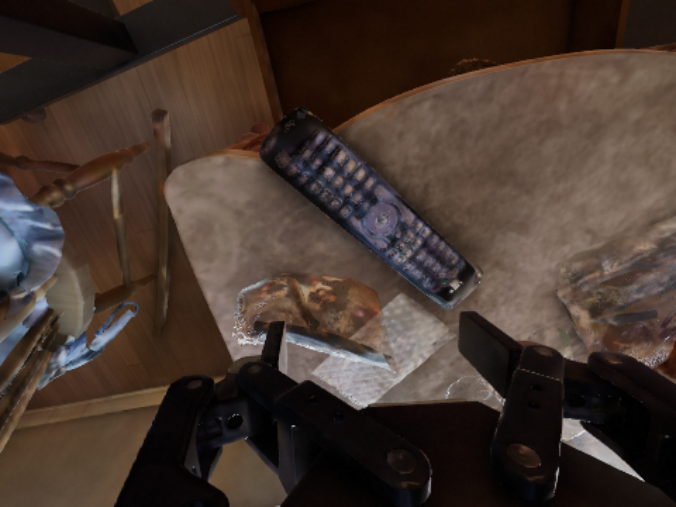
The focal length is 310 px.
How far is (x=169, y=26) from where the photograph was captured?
54.2 centimetres

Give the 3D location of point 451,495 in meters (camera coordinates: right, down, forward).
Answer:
(0.022, 0.049, 0.066)

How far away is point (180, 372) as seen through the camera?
1014mm

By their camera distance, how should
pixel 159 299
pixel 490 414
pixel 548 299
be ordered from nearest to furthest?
pixel 490 414 < pixel 548 299 < pixel 159 299

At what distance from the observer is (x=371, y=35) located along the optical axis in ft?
1.326

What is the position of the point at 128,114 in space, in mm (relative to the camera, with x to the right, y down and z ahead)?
(-490, -322, 688)

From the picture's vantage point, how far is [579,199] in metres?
0.282

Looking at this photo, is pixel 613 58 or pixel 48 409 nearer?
pixel 613 58

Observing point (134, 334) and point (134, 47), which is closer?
point (134, 47)

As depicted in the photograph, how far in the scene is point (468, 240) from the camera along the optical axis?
0.944ft

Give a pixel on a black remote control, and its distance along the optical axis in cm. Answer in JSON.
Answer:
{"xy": [442, 266], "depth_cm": 26.4}

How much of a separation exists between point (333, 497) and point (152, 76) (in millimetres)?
853

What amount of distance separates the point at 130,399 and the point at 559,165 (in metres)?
1.294

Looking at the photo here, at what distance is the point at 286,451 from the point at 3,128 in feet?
3.363

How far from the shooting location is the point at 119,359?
0.969 m

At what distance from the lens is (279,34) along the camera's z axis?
39.2 centimetres

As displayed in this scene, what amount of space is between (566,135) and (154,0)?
0.669 meters

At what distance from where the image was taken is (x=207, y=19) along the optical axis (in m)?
0.544
